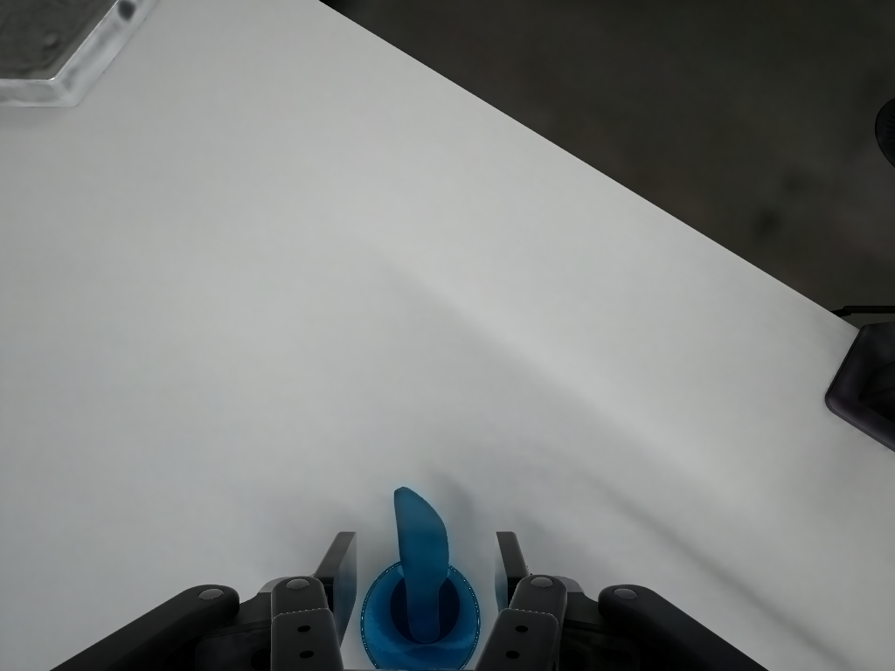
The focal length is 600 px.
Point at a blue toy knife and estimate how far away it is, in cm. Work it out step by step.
Position in the image: (419, 573)
Edges: (402, 566), (449, 561)
Apparent size = √((449 − 402)² + (566 − 561)²) = 47 px
True size ≈ 1.7 cm
Depth = focal length × true size / apparent size = 600 × 1.7 / 47 = 21.7 cm
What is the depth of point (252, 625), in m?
0.132
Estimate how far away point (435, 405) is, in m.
0.283
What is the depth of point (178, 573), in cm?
25.8
